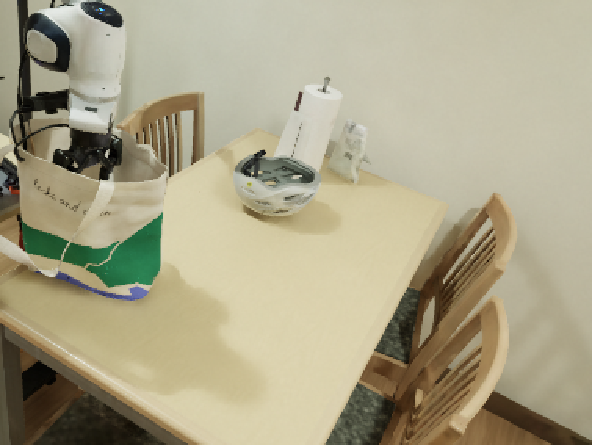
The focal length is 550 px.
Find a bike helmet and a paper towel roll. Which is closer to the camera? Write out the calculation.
Bike helmet: pixel (257, 193), depth ≈ 149.4 cm
Paper towel roll: pixel (310, 135), depth ≈ 170.2 cm
Compare the depths: 149.4 < 170.2
Closer to the camera: bike helmet
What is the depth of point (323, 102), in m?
1.637
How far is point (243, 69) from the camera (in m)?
2.102
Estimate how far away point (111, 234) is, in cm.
106.8
